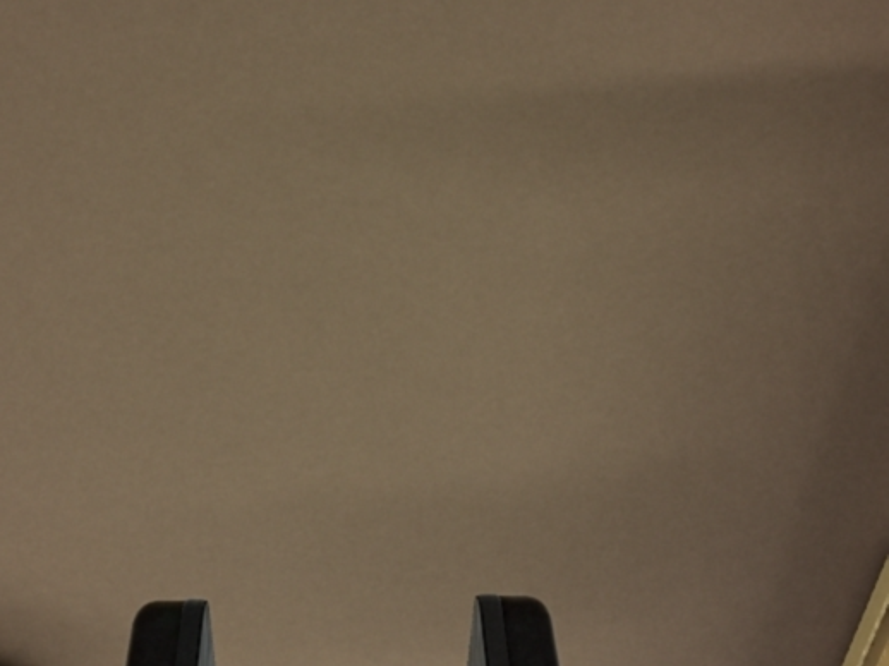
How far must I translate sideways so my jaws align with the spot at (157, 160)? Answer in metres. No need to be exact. 0.04m to the left
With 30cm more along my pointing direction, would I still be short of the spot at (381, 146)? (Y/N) N
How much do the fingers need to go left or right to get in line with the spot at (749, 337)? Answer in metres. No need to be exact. 0.11m to the right
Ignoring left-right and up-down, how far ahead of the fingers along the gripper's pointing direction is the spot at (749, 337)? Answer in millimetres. 184mm
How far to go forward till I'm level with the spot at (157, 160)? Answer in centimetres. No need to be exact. 16cm
